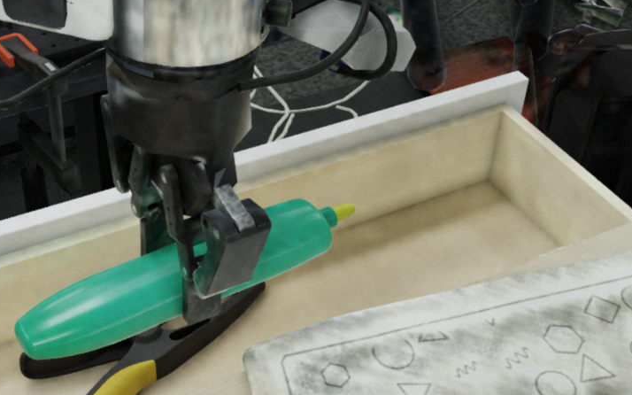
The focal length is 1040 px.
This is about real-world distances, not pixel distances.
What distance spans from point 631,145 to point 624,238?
4.145 ft

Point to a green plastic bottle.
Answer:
[106,307]

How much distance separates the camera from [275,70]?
250.0 cm

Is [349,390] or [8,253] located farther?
[8,253]

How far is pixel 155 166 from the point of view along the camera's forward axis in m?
0.56

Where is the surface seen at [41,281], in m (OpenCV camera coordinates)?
(-0.221, 0.067, 0.837)

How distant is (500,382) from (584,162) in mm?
1459

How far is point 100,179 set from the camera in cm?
121.9

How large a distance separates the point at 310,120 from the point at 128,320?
1802 millimetres

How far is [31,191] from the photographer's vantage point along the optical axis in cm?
112.9

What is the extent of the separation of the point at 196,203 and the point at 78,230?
33.9cm

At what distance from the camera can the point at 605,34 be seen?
215.6 centimetres

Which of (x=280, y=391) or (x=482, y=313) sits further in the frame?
(x=482, y=313)

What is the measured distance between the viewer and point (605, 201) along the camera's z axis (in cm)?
91.3

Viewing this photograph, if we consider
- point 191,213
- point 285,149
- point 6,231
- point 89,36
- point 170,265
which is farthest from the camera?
point 285,149

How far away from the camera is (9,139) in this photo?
82.55 inches

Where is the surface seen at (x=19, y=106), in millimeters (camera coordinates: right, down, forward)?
(-285, -87, 1004)

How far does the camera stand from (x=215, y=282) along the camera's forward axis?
53.5 cm
